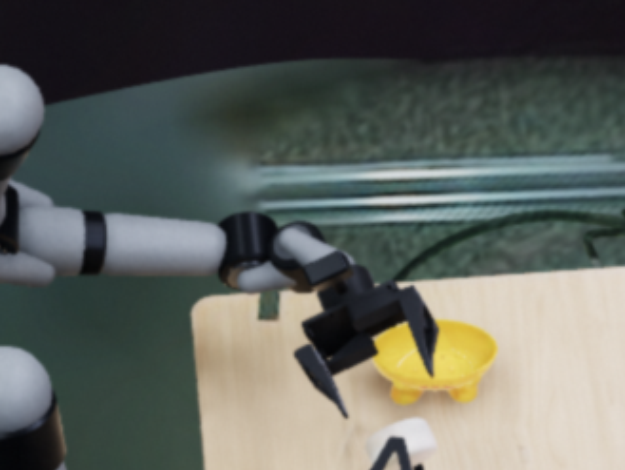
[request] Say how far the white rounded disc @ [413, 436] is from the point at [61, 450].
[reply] 0.47 metres.
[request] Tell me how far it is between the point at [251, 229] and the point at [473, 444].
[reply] 0.31 metres.
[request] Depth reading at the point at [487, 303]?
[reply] 4.65 metres.
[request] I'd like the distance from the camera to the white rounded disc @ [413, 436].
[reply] 4.29 metres.
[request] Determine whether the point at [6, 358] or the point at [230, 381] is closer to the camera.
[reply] The point at [6, 358].
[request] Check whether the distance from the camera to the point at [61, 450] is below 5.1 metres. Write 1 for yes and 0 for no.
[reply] 1
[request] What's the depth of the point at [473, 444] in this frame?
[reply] 4.53 metres.
